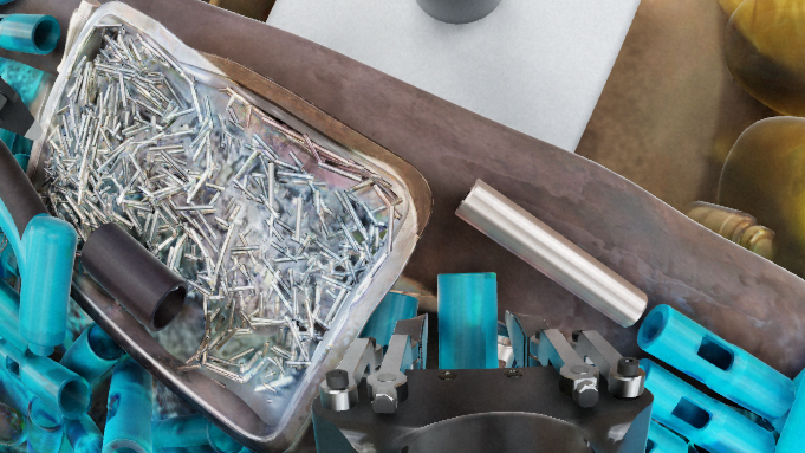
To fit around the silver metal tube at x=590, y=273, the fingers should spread 0.8 inches.
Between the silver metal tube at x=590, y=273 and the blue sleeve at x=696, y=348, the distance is 3.0 inches.
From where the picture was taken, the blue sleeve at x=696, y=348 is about 8.4 inches away.
